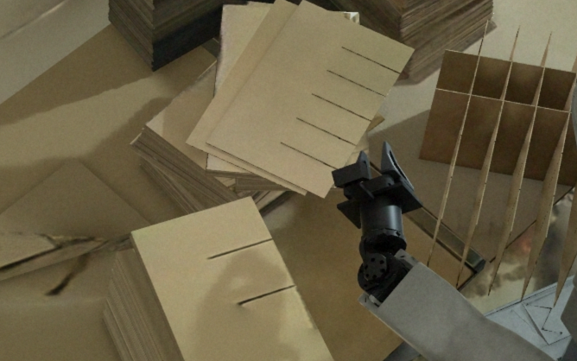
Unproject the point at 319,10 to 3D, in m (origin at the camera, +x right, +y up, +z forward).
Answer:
(0.049, 0.270, 2.607)

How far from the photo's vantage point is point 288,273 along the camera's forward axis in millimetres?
2355

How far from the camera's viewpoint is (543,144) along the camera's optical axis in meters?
2.654

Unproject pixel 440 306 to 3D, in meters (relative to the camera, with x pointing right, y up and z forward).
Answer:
(0.194, -0.161, 2.099)

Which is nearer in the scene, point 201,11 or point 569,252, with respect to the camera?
point 569,252

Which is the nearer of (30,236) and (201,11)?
(30,236)

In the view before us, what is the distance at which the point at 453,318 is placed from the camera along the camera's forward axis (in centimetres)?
208.3

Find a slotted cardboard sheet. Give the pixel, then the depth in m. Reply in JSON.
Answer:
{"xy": [306, 68], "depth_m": 2.542}

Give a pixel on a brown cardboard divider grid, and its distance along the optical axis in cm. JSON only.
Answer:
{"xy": [488, 115], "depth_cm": 261.4}

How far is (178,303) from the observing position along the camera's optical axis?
7.582ft

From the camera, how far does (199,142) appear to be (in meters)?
2.454

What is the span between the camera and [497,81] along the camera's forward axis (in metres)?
2.669

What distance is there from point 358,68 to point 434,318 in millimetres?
579

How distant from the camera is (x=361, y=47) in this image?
8.443 ft

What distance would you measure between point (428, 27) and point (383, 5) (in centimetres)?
10.7

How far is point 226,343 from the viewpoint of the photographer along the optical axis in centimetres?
228.4

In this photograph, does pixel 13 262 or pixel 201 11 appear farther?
pixel 201 11

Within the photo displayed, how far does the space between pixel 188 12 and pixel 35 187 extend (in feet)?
1.280

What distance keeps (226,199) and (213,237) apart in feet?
0.431
